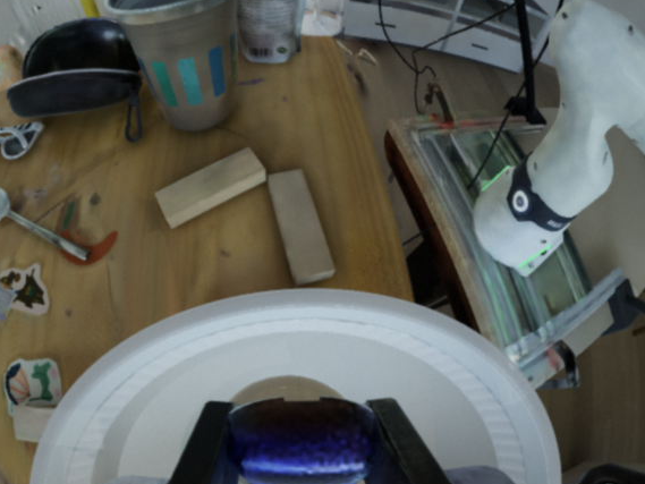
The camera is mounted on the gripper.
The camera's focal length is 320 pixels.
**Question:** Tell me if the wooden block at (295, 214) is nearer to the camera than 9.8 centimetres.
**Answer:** no

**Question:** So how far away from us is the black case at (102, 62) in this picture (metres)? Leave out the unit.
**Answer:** 0.242

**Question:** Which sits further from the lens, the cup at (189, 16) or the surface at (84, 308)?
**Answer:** surface at (84, 308)

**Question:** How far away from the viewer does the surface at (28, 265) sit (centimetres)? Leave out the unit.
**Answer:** 17.3

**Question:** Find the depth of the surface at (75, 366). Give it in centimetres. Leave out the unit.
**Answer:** 15.5

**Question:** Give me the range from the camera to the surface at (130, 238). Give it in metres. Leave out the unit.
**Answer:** 0.196

